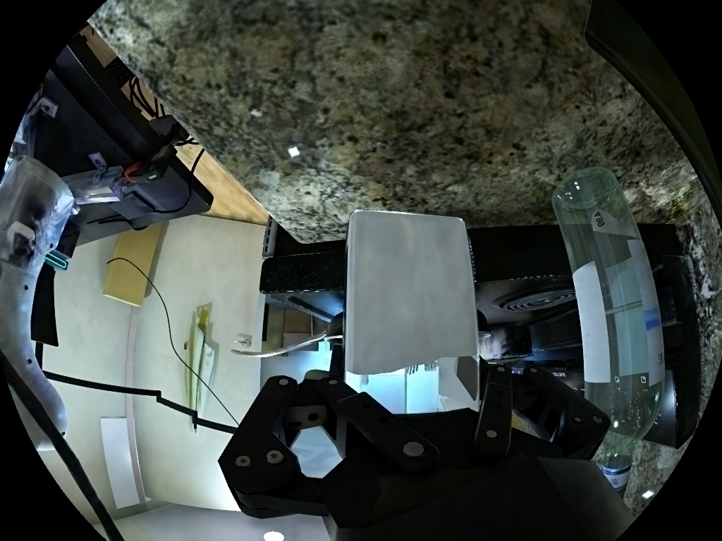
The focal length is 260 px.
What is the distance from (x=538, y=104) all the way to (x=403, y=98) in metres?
0.08

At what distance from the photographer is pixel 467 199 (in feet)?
0.68

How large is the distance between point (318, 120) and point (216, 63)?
71mm

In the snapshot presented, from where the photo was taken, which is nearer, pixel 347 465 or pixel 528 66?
pixel 347 465

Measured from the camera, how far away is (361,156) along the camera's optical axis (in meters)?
0.17

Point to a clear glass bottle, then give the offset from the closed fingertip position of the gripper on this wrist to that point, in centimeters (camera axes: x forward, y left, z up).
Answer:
[586, 199], offset (-2.2, -15.1, 11.1)

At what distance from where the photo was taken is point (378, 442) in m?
0.07

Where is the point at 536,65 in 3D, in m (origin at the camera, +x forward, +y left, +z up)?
(0.081, -0.093, 0.109)

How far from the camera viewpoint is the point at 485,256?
25.2 cm

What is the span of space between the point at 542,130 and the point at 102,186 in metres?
0.52

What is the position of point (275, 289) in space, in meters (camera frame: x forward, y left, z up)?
(0.301, 0.105, -0.023)

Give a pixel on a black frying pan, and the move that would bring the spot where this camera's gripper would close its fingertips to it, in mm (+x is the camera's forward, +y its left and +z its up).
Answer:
(328, 334), offset (194, 72, -37)

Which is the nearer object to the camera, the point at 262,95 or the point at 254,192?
the point at 262,95

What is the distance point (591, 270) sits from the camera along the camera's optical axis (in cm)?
13.6

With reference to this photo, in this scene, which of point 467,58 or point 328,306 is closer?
point 467,58

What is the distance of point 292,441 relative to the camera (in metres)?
0.09

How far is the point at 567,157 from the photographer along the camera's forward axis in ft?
0.46

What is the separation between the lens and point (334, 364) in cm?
12.4

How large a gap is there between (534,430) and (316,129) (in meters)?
0.21
